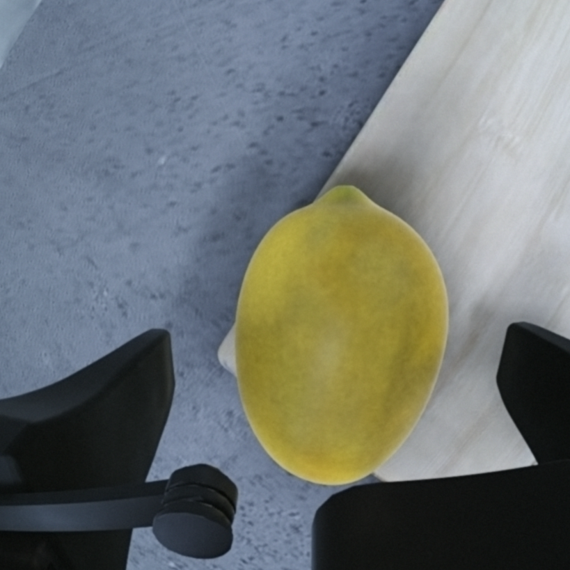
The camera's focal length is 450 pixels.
(1) the depth at the yellow lemon @ column 376, row 309? Reply in plain English.
Solution: About 98 mm.
(2) what depth is the surface at column 204, row 109 at
Reply in plain English.
Solution: 203 mm from the camera.
(3) Depth reading at the surface at column 321, row 79? Reply in plain English.
Solution: That's 184 mm.
(4) Taking depth into account, what's the distance between the surface at column 204, row 109 and the yellow lemon @ column 376, row 309? Reply in plain English.
Solution: 151 mm or so.
(5) Let me know the depth of the surface at column 23, row 208. Reply in plain English.
Solution: I'd say 246 mm.
(6) From this vantage point, how far off is the surface at column 472, row 460? Reply in plain English.
Solution: Close to 146 mm.
